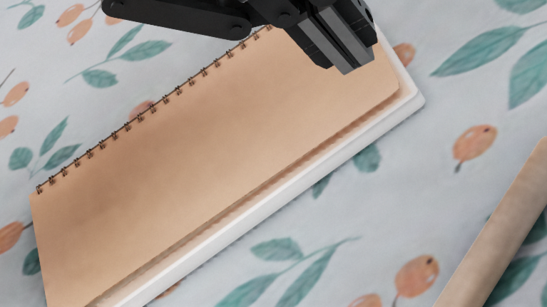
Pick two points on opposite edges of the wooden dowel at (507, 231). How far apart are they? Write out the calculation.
Real span ≈ 1.6 cm
Endpoints: (488, 219), (522, 241)
Apparent span = √((522 − 488)² + (241 − 219)²) = 40 px
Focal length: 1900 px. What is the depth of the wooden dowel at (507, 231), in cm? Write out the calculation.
Distance from the camera = focal length × real span / apparent span = 1900 × 1.6 / 40 = 76.0 cm
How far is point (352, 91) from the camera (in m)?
0.913
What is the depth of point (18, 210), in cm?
105.1
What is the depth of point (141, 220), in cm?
94.1
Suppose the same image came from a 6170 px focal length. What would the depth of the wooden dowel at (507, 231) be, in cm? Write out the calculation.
Distance from the camera = focal length × real span / apparent span = 6170 × 1.6 / 40 = 246.8 cm
